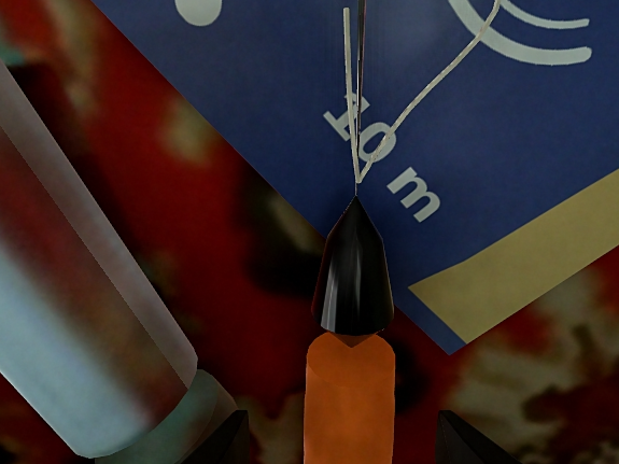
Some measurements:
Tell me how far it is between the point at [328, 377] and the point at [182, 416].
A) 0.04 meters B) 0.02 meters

A) 0.04 meters

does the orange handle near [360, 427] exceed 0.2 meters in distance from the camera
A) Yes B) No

B) No

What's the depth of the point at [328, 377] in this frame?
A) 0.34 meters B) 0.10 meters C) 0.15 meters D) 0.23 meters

B) 0.10 meters

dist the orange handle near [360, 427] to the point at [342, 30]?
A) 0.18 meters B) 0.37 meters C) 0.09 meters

C) 0.09 meters

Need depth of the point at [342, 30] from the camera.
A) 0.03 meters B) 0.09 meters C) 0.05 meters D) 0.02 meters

B) 0.09 meters

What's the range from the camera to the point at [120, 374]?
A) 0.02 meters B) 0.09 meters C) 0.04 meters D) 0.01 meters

B) 0.09 meters

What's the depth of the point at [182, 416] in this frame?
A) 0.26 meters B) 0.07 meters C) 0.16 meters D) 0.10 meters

D) 0.10 meters

